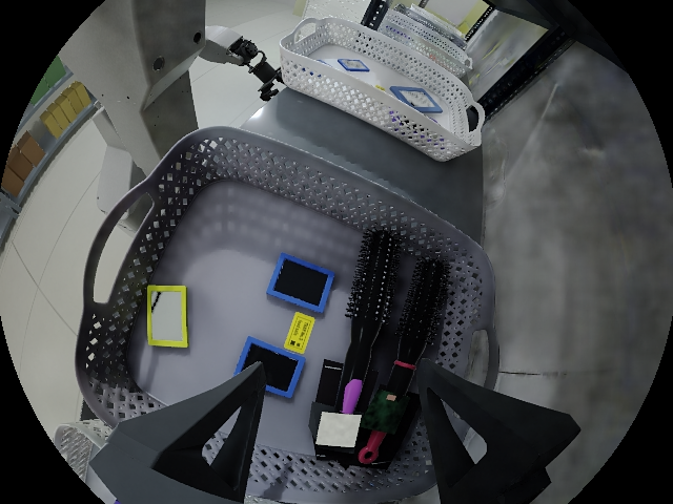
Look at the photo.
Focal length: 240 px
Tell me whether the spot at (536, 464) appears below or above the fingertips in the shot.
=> below
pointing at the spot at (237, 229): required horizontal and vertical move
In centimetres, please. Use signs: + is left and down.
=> (9.8, -4.9)
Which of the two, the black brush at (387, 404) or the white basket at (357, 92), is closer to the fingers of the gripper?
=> black brush
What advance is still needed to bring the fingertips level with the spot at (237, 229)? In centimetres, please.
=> 12.6
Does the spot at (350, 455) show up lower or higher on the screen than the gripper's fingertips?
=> lower
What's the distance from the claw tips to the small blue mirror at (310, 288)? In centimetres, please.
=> 11.6
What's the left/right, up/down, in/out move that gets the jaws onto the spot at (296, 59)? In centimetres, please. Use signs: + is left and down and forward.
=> (5.7, -26.6, 20.6)
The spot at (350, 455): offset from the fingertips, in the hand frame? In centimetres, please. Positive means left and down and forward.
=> (-1.1, 14.9, 2.7)
